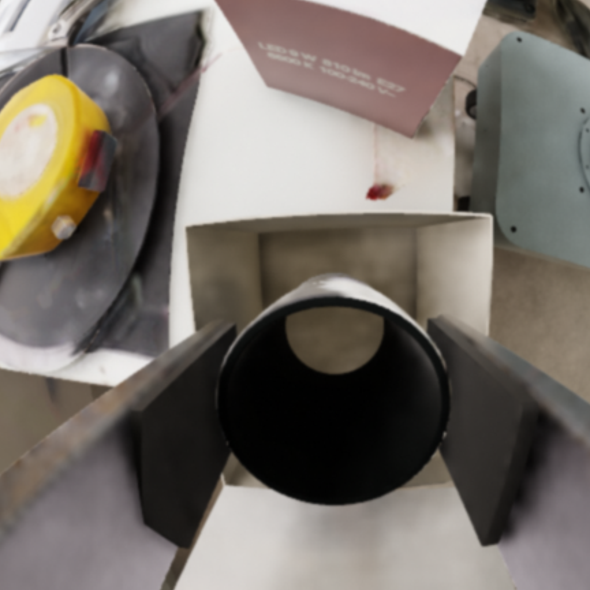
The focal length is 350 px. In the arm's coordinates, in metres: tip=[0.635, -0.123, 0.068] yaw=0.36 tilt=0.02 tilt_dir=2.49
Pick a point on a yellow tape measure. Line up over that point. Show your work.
Yellow tape measure: pixel (23, 178)
Going straight down, the gripper lands at: (336, 308)
Offset right in the picture ~ -0.150 m
Offset up in the picture ~ 0.084 m
Picture right, in the arm's axes = (cos(yaw), sin(yaw)) = (cos(0.36), sin(0.36)) = (0.936, 0.352)
Picture up, in the arm's axes = (-sin(yaw), cos(yaw)) = (-0.352, 0.936)
Move = offset right * picture right + offset up * picture up = -0.150 * (0.936, 0.352) + 0.084 * (-0.352, 0.936) = (-0.170, 0.026) m
Target = tip + move = (0.635, -0.123) + (-0.170, 0.026) = (0.465, -0.097) m
Length of the move = sqrt((-0.170)**2 + 0.026**2) = 0.172 m
Lined up already (within 0.02 m)? 0.172 >= 0.02, so no
